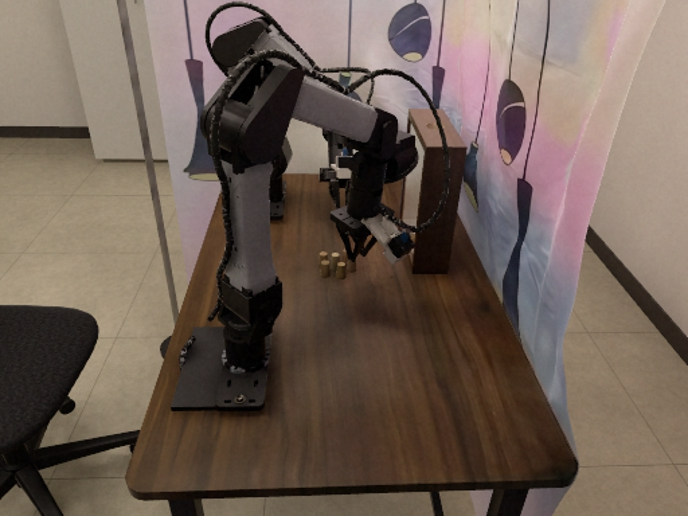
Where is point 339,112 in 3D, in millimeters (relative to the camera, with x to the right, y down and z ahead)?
(-7, -203, 760)

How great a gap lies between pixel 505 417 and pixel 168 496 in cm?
47.6

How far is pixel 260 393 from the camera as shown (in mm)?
803

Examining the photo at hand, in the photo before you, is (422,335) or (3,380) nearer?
(422,335)

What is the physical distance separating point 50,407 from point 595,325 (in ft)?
6.27

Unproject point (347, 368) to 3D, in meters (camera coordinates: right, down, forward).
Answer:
(0.005, 0.178, 0.876)

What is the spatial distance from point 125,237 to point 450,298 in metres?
2.05

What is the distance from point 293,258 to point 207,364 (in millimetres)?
349

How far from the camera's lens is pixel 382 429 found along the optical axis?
0.78 m

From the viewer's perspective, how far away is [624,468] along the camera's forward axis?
1604 millimetres

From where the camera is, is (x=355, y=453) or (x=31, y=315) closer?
(x=355, y=453)

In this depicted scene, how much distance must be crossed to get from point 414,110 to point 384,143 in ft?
1.11

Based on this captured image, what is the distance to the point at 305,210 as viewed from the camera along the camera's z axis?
1.34m

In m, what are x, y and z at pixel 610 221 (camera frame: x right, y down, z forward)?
(1.229, -0.170, 2.514)

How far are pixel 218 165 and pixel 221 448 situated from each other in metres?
0.38

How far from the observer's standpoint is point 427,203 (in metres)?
1.03

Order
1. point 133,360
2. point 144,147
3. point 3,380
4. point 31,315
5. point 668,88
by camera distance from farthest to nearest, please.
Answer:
point 668,88 > point 133,360 > point 144,147 > point 31,315 > point 3,380

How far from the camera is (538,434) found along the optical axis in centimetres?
77.4

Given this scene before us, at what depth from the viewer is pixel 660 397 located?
184.9cm

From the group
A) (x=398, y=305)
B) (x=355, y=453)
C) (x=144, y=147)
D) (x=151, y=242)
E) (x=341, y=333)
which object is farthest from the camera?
(x=151, y=242)

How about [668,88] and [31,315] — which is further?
[668,88]

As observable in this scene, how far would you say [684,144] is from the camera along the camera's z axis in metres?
2.01

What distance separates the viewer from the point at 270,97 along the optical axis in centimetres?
63.8
